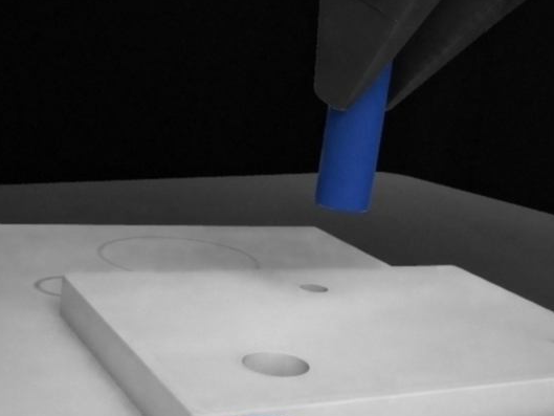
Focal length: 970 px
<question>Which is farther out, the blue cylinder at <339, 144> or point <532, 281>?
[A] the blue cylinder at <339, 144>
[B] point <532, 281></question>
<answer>[B]</answer>
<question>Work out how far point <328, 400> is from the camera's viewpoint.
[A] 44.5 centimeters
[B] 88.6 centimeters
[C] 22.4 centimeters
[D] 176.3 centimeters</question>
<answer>[C]</answer>
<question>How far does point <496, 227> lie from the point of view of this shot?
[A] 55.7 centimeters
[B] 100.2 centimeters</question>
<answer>[A]</answer>
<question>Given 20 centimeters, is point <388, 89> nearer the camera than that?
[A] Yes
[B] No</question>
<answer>[B]</answer>
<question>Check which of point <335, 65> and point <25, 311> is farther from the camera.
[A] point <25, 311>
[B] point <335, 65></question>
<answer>[A]</answer>
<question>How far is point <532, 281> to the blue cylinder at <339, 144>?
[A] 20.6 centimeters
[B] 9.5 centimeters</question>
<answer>[A]</answer>
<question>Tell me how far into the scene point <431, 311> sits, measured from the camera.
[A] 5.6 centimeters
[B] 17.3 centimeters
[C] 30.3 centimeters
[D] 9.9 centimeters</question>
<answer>[C]</answer>
